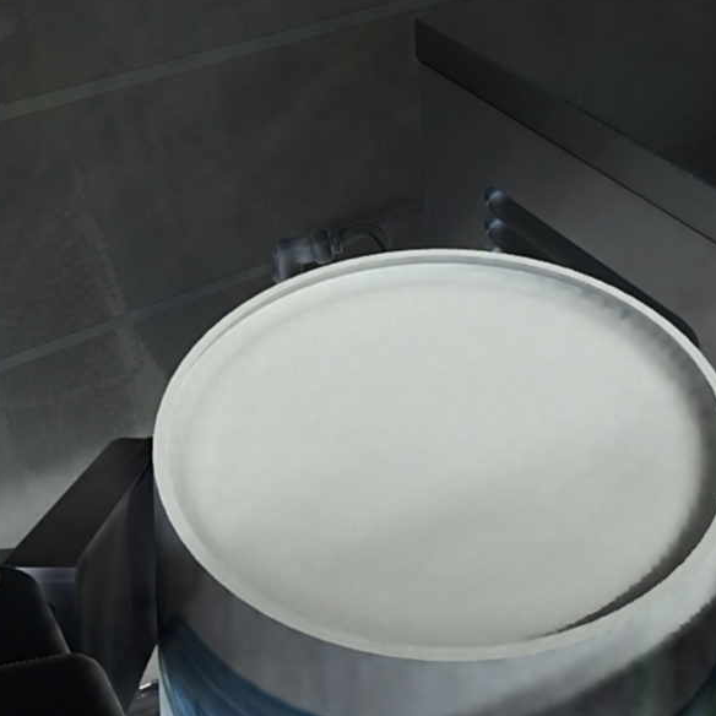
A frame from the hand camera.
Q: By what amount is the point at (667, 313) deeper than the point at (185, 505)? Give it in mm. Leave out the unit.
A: 203
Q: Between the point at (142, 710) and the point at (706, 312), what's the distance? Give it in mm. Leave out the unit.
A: 375
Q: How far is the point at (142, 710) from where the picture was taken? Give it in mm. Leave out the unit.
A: 549
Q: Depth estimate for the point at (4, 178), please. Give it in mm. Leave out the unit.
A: 392
